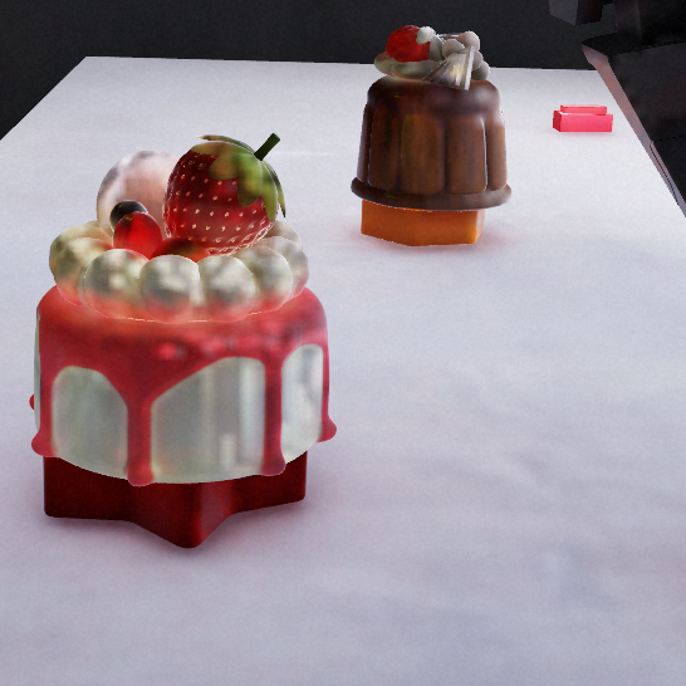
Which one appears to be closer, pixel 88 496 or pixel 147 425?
pixel 147 425

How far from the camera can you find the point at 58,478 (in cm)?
30.5

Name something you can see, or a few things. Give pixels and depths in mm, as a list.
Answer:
- chocolate cake [431,88]: 528 mm
- strawberry cake [214,332]: 286 mm

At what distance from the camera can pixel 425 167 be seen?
0.531 m

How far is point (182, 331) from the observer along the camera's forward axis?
0.936 ft

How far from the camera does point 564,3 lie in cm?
31.9

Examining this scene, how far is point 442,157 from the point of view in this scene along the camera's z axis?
1.741ft

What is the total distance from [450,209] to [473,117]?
36mm

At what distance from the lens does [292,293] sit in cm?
30.3

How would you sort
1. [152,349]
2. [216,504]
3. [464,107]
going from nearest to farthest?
[152,349], [216,504], [464,107]

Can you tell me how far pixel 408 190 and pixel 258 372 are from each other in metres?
0.256

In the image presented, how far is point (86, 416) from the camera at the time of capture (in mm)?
290

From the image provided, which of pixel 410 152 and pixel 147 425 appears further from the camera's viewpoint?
pixel 410 152

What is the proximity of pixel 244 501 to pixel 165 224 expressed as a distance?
0.063m

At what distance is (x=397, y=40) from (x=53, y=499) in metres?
0.288

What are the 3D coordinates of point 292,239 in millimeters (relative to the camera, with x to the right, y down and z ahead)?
(-11, -23, 314)

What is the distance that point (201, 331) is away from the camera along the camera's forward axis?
286 millimetres

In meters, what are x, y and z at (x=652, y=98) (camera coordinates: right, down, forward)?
(0.065, -0.051, 0.295)
